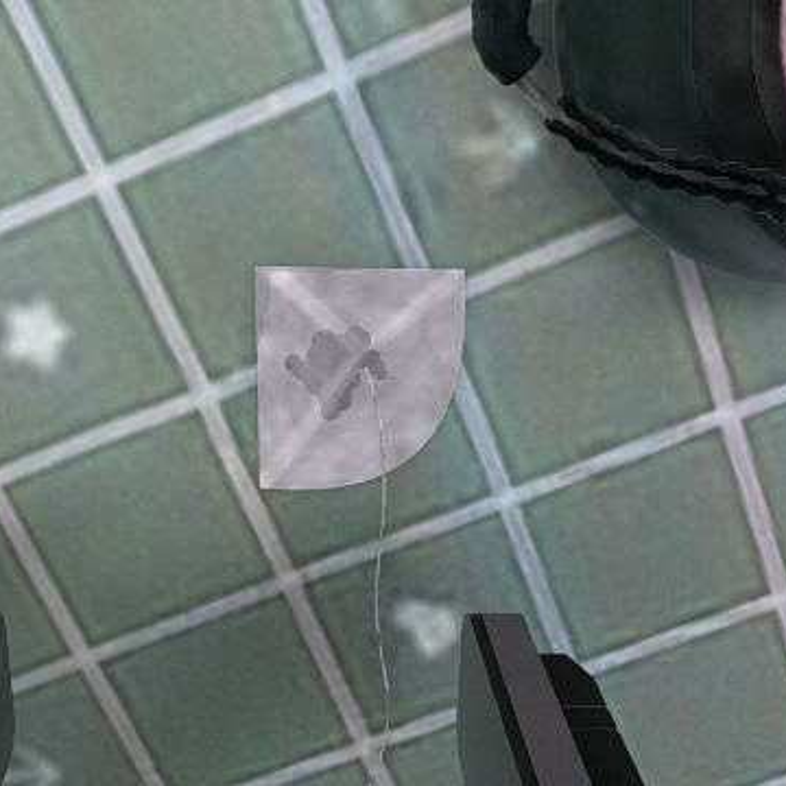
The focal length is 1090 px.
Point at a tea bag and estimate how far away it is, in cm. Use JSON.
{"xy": [311, 413], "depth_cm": 21.2}
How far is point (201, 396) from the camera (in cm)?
22.4
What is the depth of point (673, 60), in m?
0.149
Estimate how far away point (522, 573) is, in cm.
23.8
